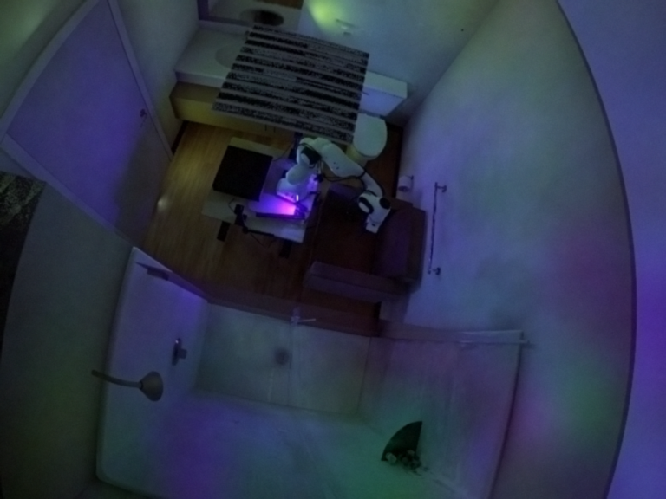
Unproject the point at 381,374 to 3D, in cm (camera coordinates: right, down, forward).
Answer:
(39.4, 100.8, 250.7)

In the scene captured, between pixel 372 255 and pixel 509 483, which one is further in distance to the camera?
pixel 372 255

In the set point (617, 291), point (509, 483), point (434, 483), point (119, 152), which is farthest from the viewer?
point (119, 152)

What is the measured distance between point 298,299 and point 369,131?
1.729 meters

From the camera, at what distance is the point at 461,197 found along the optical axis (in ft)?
6.550

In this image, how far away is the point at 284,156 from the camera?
246.2 centimetres

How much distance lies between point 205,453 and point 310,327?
1719 mm

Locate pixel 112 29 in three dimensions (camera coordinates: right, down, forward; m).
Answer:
(-1.255, -1.255, 1.281)

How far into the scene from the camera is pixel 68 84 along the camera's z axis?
113.8 cm

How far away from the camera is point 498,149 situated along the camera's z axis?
5.456 ft

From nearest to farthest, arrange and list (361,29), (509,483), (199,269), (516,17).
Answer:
(509,483), (516,17), (361,29), (199,269)

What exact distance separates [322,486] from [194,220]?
8.257ft

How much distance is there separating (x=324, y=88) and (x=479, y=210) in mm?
1429

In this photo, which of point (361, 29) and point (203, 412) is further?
point (361, 29)

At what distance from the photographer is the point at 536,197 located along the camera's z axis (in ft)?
4.247

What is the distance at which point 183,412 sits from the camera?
174.0 cm

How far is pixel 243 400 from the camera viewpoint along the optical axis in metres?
2.499

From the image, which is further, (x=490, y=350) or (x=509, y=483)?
(x=490, y=350)

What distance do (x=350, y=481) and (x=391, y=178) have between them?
2944 mm

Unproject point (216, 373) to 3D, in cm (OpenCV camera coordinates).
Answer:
(-102.4, 109.2, 263.5)

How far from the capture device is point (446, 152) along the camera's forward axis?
234.9 cm

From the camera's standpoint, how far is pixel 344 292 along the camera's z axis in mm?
2730

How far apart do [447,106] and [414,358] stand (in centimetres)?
198.7
